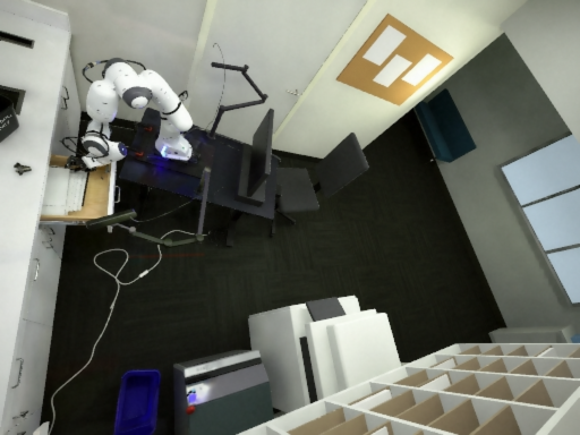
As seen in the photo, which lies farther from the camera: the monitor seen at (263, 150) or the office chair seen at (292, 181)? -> office chair
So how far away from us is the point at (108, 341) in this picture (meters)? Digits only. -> 1.81
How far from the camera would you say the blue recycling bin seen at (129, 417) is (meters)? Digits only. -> 1.72
